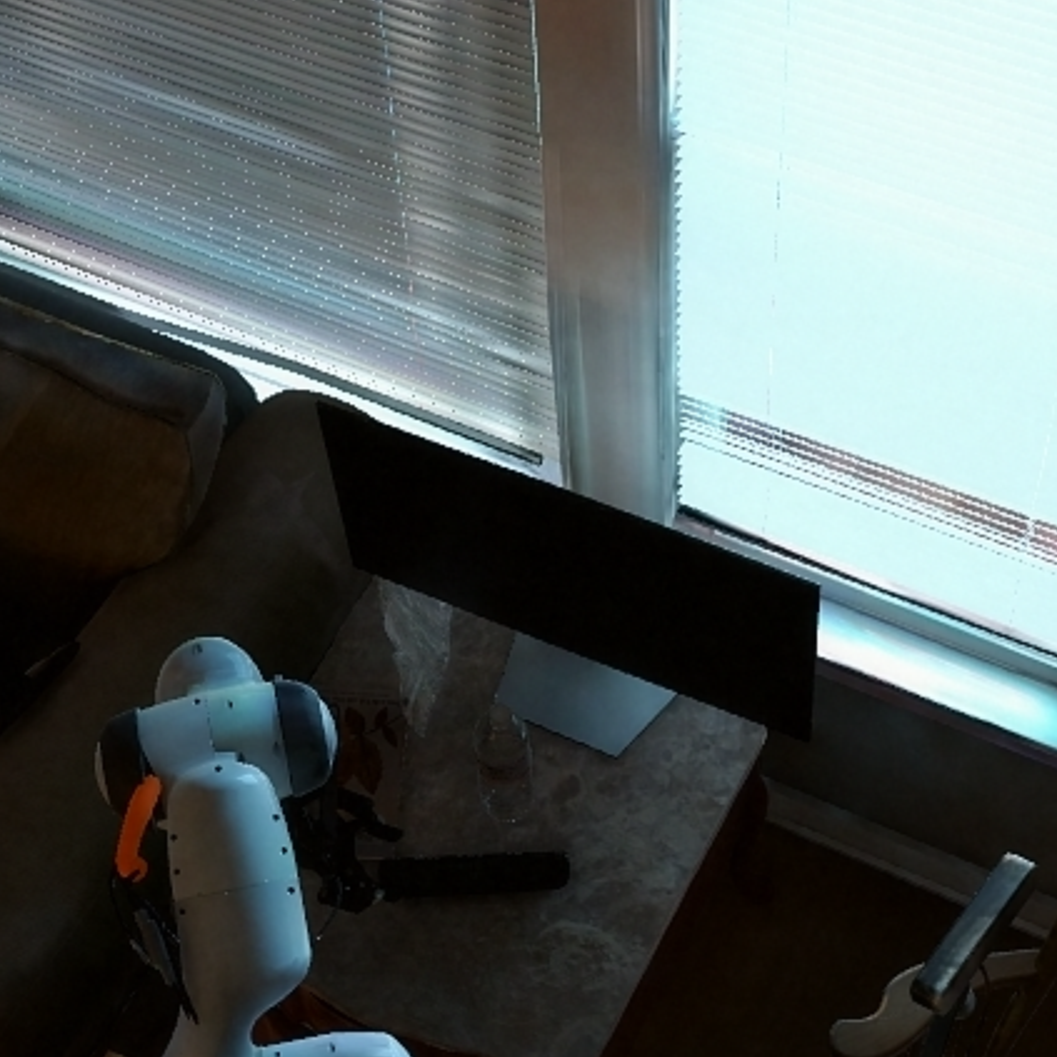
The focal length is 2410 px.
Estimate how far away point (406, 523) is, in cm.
285.1
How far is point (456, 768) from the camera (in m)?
2.931
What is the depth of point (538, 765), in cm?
292.8
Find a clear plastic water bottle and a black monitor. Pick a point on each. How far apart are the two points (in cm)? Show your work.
Clear plastic water bottle: at (501, 760), depth ~ 276.6 cm
Black monitor: at (645, 588), depth ~ 271.0 cm
Gap across the image ~ 25.9 cm
Depth gap = 276.6 - 271.0 = 5.6 cm
Distance = sqrt(gap across the image**2 + depth gap**2) = sqrt(25.9**2 + 5.6**2) = 26.5 cm
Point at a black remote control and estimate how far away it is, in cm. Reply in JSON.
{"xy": [538, 868], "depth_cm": 280.6}
